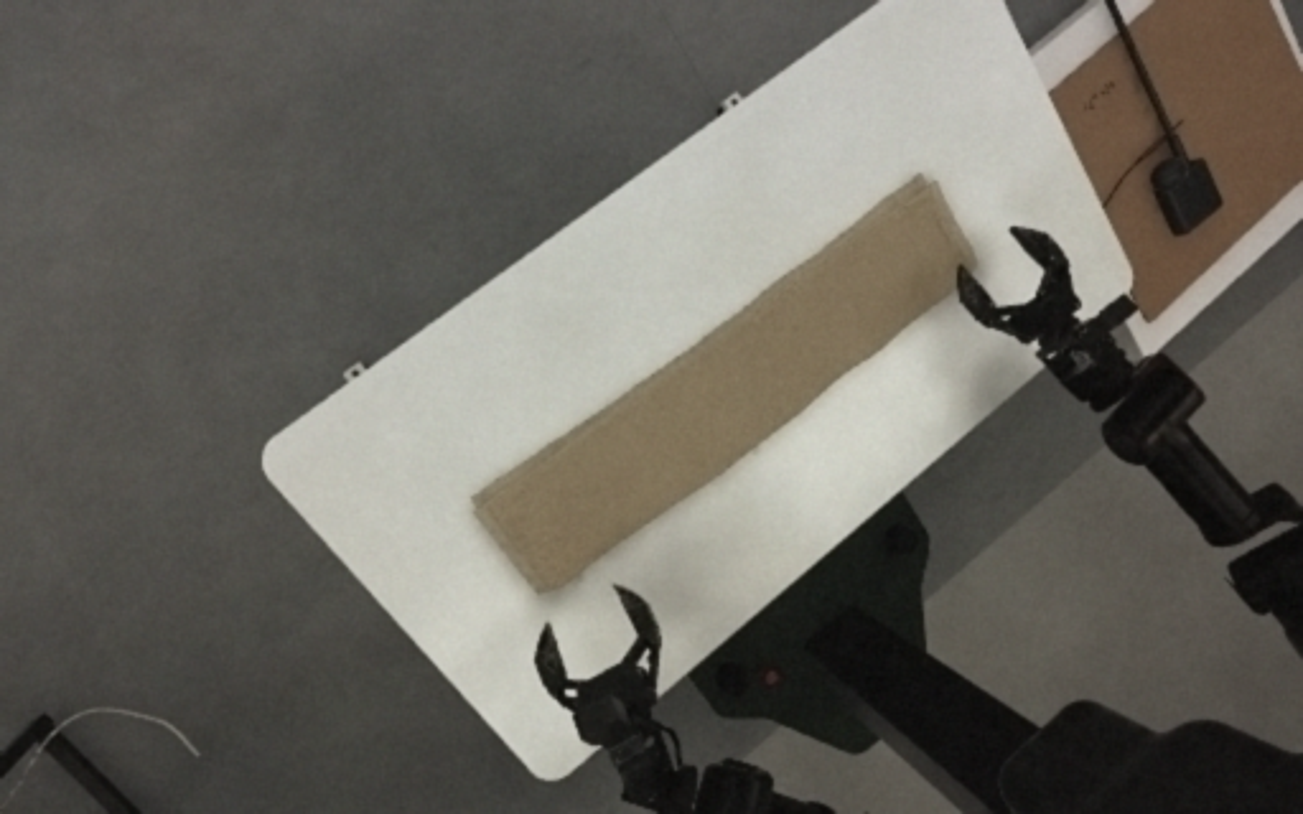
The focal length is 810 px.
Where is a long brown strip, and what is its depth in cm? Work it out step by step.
Pixel: (540, 522)
Endpoints: (503, 552), (958, 224)
Apparent size = √((958 - 503)² + (552 - 224)²) = 561 px
Real size ≈ 78.8 cm
Depth = focal length · real size / apparent size = 810 · 78.8 / 561 = 113.8 cm
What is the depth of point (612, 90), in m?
1.807
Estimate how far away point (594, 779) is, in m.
1.973
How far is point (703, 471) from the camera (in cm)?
110.5
